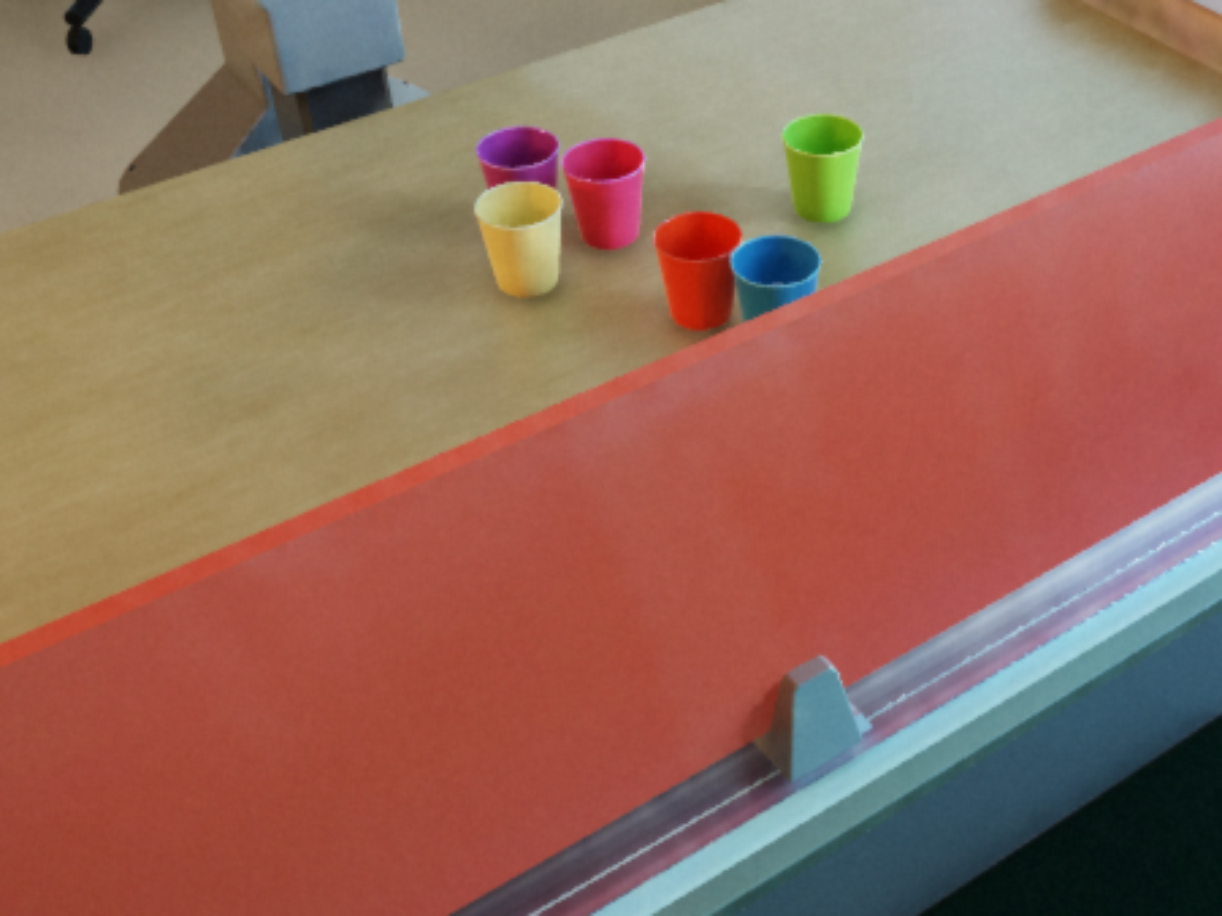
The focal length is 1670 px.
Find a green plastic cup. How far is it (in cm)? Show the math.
Position in the image: (819, 153)
Edges: (822, 113), (822, 221)
Size in pixels = 221 - 113 = 108 px
Actual size: about 10.3 cm
Depth = focal length * actual size / size in pixels = 1670 * 10.3 / 108 = 159.3 cm
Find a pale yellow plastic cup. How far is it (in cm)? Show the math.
Position in the image: (535, 210)
Edges: (517, 182), (517, 297)
Size in pixels = 297 - 182 = 115 px
Actual size: about 10.3 cm
Depth = focal length * actual size / size in pixels = 1670 * 10.3 / 115 = 149.6 cm
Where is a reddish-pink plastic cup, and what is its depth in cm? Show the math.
Position in the image: (597, 193)
Edges: (602, 138), (602, 248)
Size in pixels = 248 - 138 = 110 px
Actual size: about 10.2 cm
Depth = focal length * actual size / size in pixels = 1670 * 10.2 / 110 = 154.9 cm
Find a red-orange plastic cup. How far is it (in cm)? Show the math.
Position in the image: (692, 242)
Edges: (697, 211), (697, 329)
Size in pixels = 329 - 211 = 118 px
Actual size: about 10.3 cm
Depth = focal length * actual size / size in pixels = 1670 * 10.3 / 118 = 145.8 cm
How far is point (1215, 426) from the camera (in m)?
1.148
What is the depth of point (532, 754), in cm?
88.0
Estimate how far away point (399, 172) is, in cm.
165.3
